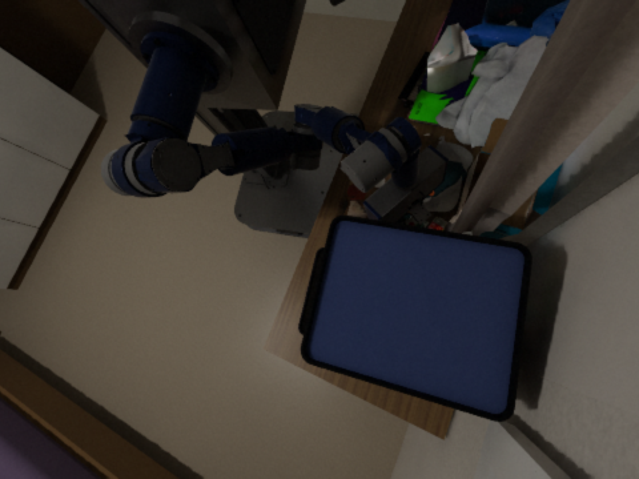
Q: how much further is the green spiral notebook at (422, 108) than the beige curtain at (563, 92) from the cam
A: roughly 22.4 inches
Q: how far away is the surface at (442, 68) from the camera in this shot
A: roughly 27.1 inches
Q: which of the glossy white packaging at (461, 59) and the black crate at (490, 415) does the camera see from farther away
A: the glossy white packaging
